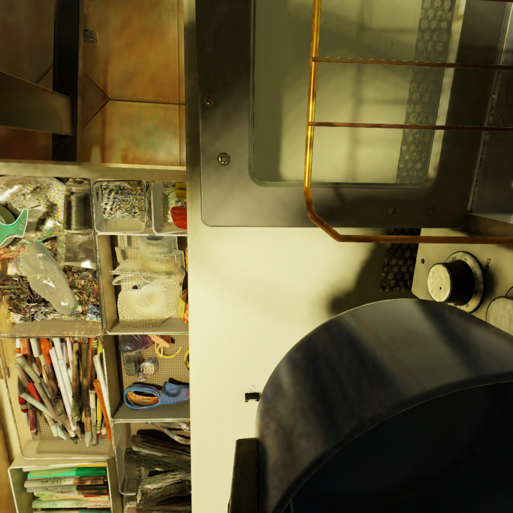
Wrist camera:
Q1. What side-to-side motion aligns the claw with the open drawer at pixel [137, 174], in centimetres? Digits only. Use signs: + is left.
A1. 12.7

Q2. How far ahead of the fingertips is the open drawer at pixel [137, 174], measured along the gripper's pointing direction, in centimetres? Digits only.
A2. 28.1

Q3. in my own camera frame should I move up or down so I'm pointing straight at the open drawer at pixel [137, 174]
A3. up

